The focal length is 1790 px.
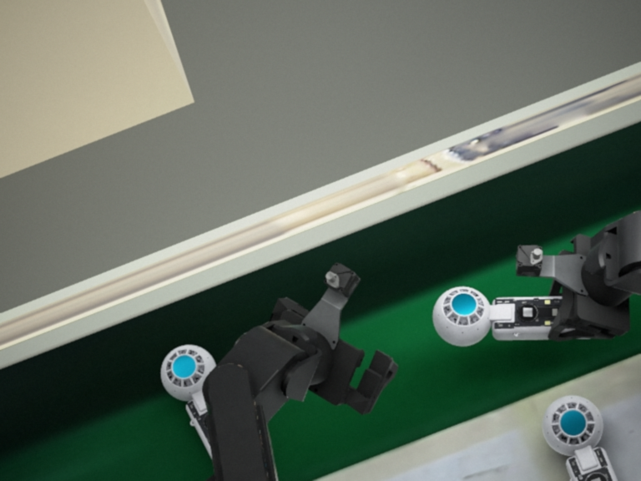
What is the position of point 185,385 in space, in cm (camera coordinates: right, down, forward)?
(-15.6, 16.8, 207.3)

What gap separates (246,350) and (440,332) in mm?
273

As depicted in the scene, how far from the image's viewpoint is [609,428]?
1.969 metres

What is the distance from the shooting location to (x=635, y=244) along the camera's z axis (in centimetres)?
180.5

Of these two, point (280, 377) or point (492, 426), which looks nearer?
point (280, 377)

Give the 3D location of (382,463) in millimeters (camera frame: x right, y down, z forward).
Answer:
(70, 250, 2009)

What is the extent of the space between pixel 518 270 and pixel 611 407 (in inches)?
9.04

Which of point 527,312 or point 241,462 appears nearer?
point 241,462

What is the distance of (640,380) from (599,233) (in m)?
0.212

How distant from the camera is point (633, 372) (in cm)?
199.6

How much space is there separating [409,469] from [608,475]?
227mm

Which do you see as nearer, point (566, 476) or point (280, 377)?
point (280, 377)

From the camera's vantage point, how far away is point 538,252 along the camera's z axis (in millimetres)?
1842

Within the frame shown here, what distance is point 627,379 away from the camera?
1994 mm

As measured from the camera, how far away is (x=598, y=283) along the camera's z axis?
1860 millimetres

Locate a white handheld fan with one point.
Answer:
(507, 317)

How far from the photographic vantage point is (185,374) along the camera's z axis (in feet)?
6.785

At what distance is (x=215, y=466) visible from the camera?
170.7cm
